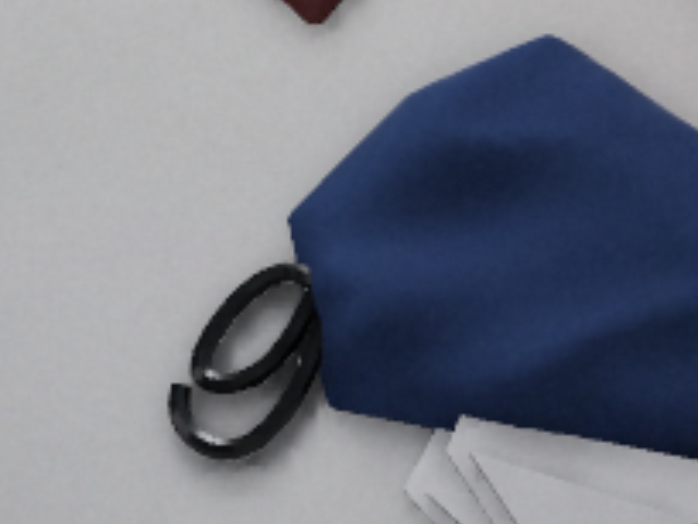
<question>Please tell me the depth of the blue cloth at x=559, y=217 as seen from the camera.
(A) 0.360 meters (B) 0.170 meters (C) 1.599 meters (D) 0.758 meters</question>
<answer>D</answer>
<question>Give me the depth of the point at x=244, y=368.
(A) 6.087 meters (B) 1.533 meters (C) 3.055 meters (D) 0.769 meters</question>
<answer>D</answer>
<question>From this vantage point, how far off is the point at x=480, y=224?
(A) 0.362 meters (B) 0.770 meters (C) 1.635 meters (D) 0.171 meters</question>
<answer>B</answer>
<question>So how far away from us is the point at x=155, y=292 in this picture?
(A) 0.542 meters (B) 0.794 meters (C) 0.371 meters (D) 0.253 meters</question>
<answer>B</answer>
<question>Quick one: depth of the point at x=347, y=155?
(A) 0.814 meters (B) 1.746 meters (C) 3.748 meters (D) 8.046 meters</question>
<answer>A</answer>
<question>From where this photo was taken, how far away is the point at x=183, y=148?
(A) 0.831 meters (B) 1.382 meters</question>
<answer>A</answer>
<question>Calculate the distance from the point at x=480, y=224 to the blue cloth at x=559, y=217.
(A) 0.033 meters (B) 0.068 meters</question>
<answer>A</answer>
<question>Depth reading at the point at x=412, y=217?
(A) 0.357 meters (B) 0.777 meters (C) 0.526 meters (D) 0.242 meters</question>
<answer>B</answer>
